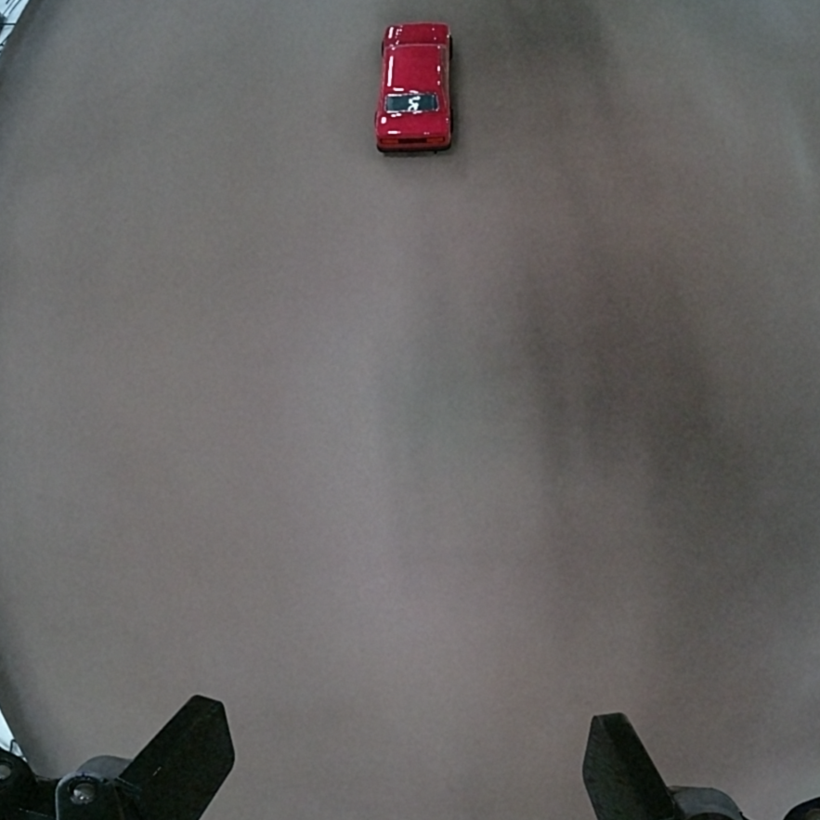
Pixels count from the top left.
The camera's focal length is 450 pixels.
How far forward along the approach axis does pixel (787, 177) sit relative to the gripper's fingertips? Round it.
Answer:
14 cm forward.
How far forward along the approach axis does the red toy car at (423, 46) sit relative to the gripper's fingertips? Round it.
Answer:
11 cm forward.
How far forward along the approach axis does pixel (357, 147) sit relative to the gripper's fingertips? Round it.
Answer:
15 cm forward.
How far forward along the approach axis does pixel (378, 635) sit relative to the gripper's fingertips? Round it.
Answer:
16 cm forward.
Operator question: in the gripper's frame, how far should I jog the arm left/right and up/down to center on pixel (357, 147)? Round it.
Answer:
You'd move 5 cm left and 25 cm up.
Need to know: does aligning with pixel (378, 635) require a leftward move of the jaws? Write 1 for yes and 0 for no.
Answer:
1
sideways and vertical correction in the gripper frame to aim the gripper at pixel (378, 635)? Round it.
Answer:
It's 3 cm left and 6 cm down.
